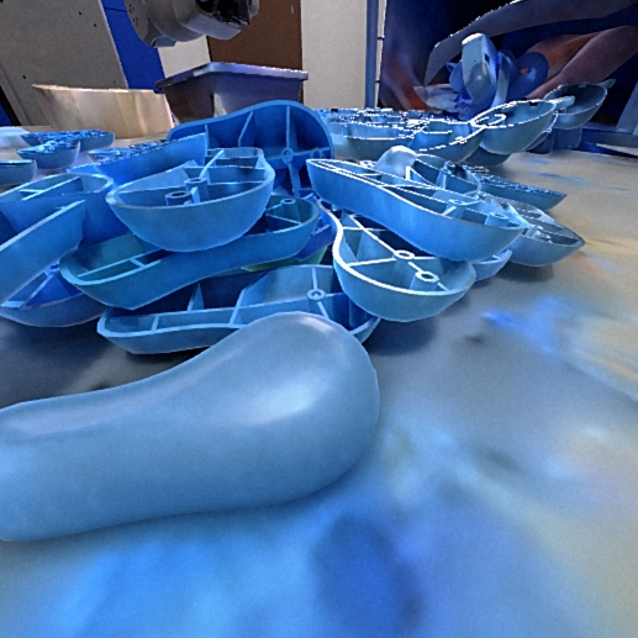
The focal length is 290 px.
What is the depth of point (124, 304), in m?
0.069
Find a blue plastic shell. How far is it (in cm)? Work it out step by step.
Pixel: (439, 209)
Opposite edges: (312, 186), (512, 243)
Apparent size = sqrt((512 - 312)^2 + (243 - 186)^2) = 208 px
Actual size ≈ 6.7 cm
Depth = focal length * actual size / apparent size = 290 * 6.7 / 208 = 9.3 cm
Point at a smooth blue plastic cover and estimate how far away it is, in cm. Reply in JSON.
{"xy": [236, 441], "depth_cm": 4.7}
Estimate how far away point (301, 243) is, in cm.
9.3
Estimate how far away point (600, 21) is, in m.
0.738
